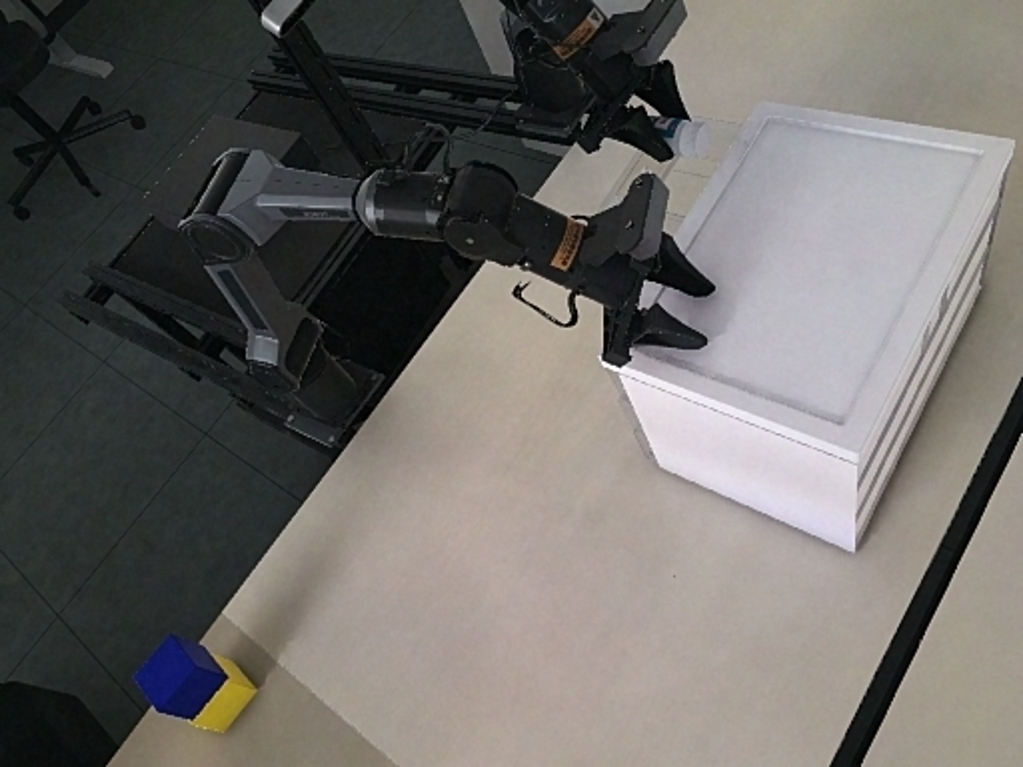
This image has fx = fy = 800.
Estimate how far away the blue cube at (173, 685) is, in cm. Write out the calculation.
Actual span ~ 8.4 cm
Endpoints: (154, 708), (205, 649)
Apparent span = sqrt((205 - 154)**2 + (708 - 649)**2) = 78 px
Depth = focal length * actual span / apparent span = 800 * 8.4 / 78 = 86.2 cm
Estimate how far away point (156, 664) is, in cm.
89.1
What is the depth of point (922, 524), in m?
0.809
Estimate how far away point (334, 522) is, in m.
1.054
